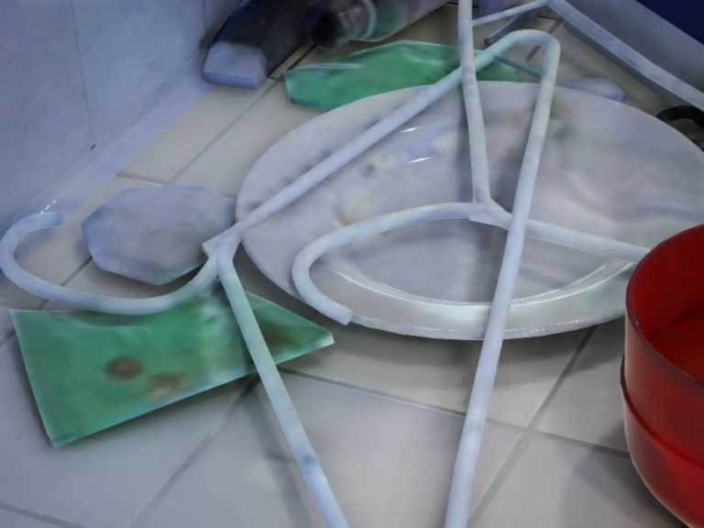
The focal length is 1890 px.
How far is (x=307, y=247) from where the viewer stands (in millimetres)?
769

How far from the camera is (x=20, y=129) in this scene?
83.5cm

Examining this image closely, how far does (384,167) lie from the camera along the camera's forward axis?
867mm

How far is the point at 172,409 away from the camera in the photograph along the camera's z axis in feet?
2.411

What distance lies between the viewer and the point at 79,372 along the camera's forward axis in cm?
74.1

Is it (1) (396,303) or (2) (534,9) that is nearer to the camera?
(1) (396,303)

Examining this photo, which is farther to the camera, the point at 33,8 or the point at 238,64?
the point at 238,64

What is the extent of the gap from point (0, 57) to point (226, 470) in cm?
22.4

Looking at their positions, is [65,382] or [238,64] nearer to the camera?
[65,382]

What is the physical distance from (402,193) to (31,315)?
0.182 m

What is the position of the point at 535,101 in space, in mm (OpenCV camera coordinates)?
(87, -77, 890)

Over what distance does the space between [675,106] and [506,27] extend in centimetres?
13.3

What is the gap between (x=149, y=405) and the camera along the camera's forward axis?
725 millimetres

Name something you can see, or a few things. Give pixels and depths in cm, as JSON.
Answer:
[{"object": "white clothes hanger", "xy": [225, 249], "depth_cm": 78.4}]

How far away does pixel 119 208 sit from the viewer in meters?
0.815

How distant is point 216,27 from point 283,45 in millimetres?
36

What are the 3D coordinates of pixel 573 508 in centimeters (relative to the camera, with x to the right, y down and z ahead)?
(7.9, 8.7, 67.3)

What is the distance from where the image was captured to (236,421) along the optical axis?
0.726 meters
